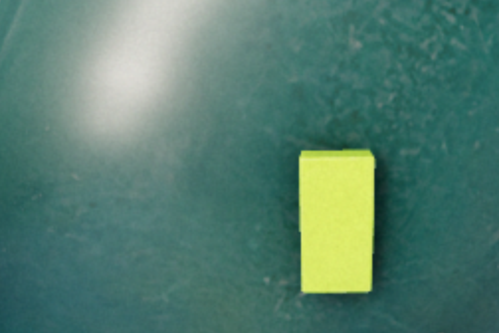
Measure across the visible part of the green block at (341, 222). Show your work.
True span ~ 2.4 cm
Endpoints: (301, 222), (373, 222)
Span in pixels = 373 - 301 = 72 px
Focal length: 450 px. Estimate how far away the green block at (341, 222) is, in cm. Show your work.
Distance from the camera = focal length * true span / span in pixels = 450 * 2.4 / 72 = 15.0 cm
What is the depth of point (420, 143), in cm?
15.8
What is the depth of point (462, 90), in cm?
15.5
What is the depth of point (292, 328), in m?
0.17
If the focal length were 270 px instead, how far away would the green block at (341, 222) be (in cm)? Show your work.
Distance from the camera = focal length * true span / span in pixels = 270 * 2.4 / 72 = 9.0 cm
